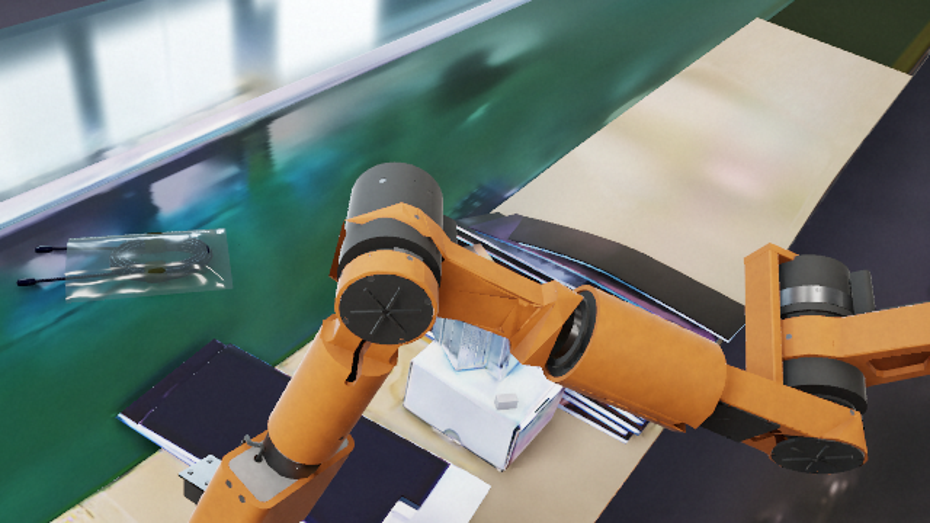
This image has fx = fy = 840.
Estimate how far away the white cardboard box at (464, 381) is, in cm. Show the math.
Real size ≈ 14.3 cm
Opposite edges: (420, 352), (538, 431)
Size in the image = √((538 − 420)² + (431 − 352)²) = 142 px
Distance = focal length × real size ÷ size in the image = 840 × 14.3 ÷ 142 = 84.6 cm
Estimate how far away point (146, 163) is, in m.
1.15
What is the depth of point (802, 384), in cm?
53.1
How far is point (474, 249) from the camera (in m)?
0.81
